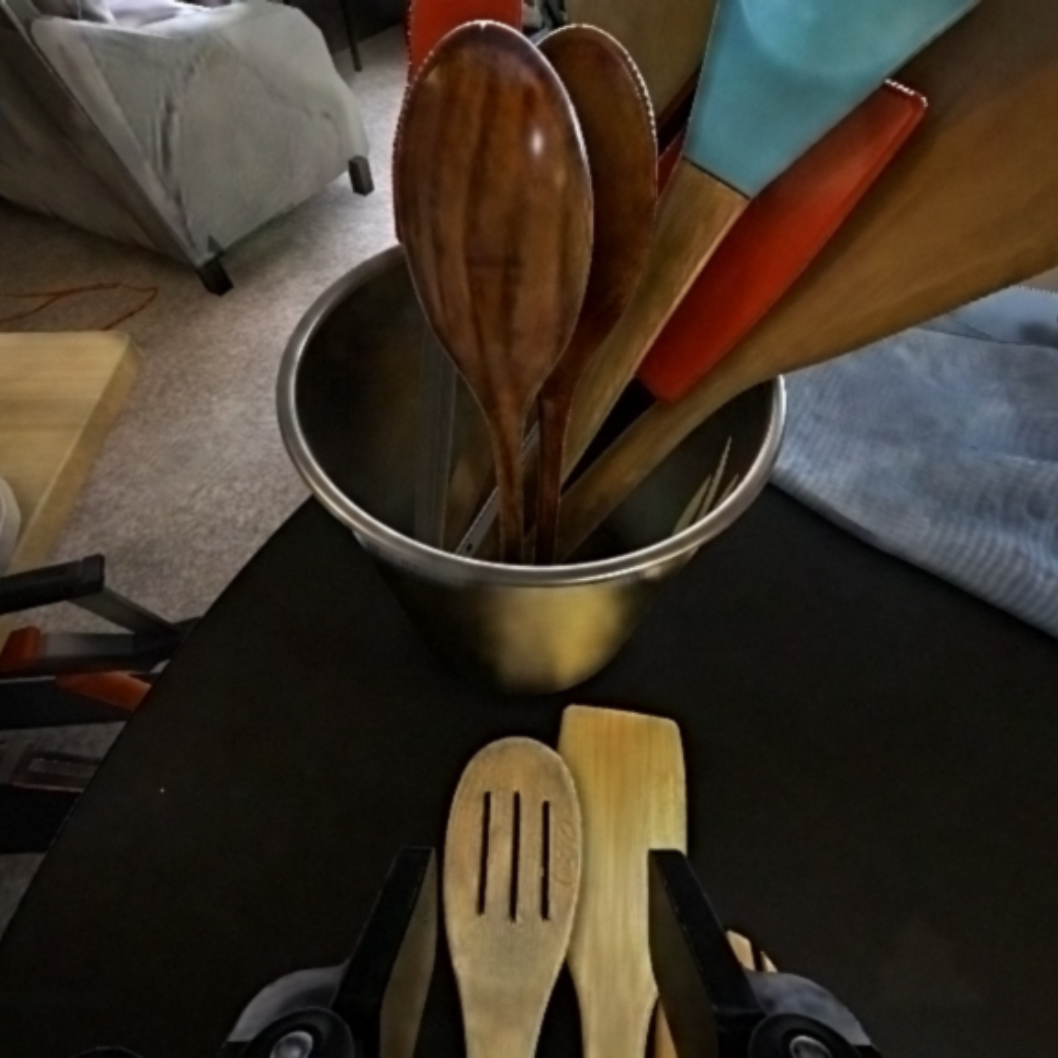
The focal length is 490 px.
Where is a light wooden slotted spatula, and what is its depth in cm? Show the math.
Location: (489, 961)
Endpoints: (442, 897), (578, 897)
Apparent span = 578 - 442 = 136 px
Actual span ≈ 5.5 cm
Depth = focal length × actual span / apparent span = 490 × 5.5 / 136 = 19.8 cm
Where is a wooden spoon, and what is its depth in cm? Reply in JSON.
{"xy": [483, 252], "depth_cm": 10.3}
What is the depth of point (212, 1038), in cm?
18.3
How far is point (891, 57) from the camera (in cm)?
10.0
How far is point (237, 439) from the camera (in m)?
1.298
